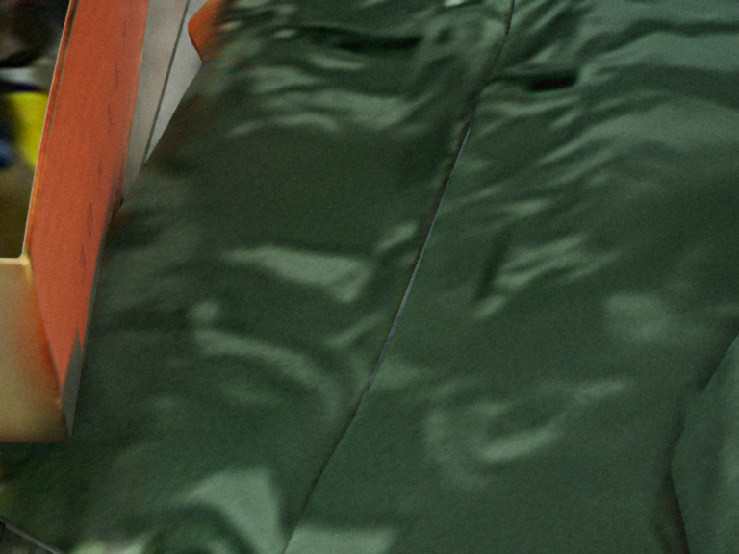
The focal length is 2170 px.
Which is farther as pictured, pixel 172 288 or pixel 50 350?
pixel 172 288

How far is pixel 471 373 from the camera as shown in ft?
2.394

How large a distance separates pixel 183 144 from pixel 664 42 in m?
0.183

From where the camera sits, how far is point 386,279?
75.8 cm

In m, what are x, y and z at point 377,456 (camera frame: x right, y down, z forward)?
(0.003, 0.059, 0.711)

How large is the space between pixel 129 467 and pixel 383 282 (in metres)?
0.117

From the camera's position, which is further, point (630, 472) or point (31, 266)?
point (630, 472)

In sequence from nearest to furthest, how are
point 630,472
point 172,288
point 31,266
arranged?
1. point 31,266
2. point 630,472
3. point 172,288

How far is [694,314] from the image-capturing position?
73.9 cm

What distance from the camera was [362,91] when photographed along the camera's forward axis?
2.633 feet

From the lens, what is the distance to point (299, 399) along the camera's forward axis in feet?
2.367

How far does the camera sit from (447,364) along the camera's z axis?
0.732m

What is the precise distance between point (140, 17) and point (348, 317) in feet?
0.537

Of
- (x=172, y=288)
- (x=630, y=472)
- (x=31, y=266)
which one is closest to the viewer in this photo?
(x=31, y=266)

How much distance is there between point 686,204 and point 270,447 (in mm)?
176

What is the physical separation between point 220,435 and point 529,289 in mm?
121

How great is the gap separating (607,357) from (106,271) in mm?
176

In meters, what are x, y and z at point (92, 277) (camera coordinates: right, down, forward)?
(-0.095, 0.000, 0.743)

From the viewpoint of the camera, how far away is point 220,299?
2.460ft

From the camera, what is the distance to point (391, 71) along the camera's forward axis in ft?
2.651

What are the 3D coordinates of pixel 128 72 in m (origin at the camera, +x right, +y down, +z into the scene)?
(-0.089, -0.076, 0.802)

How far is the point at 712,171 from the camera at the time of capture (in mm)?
778

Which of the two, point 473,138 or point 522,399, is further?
point 473,138
